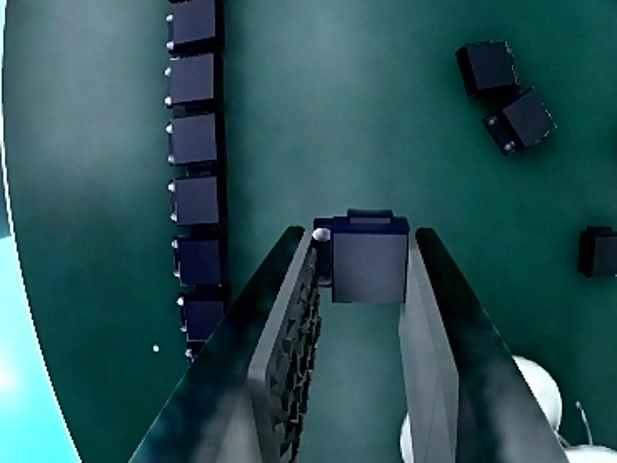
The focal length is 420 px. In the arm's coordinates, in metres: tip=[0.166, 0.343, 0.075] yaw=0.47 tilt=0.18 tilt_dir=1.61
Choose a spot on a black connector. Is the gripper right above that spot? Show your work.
Black connector: pixel (484, 64)
Going straight down, the gripper lands at: (351, 243)
Gap right in the picture ≈ 0.040 m
Gap up in the picture ≈ 0.059 m
Picture right, in the arm's axes = (cos(yaw), sin(yaw)) = (cos(0.47), sin(0.47)) = (0.892, 0.453)
Picture up, in the arm's axes = (-sin(yaw), cos(yaw)) = (-0.453, 0.892)
Move = gap right · picture right + gap up · picture up = 0.040 · (0.892, 0.453) + 0.059 · (-0.453, 0.892) = (0.009, 0.071) m
Goal = tip + move = (0.166, 0.343) + (0.009, 0.071) = (0.175, 0.414) m
Distance to move = √(0.009² + 0.071²) = 0.072 m
Lined up (within 0.02 m)? 0.072 ≥ 0.02, so no
